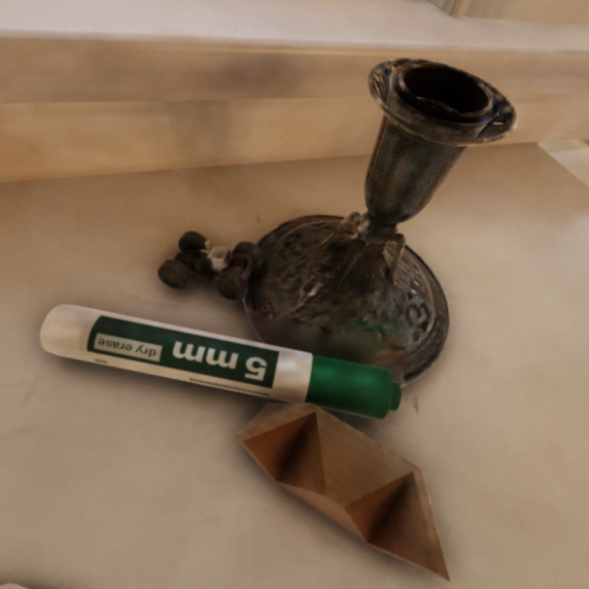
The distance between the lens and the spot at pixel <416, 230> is 19.9 centimeters.
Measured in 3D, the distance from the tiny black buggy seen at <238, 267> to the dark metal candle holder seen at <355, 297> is 4.7 centimeters.
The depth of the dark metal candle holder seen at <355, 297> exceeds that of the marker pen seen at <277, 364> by 2.0 centimeters.
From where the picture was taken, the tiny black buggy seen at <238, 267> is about 14.2 centimeters away.
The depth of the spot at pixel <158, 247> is 16.3 centimeters.
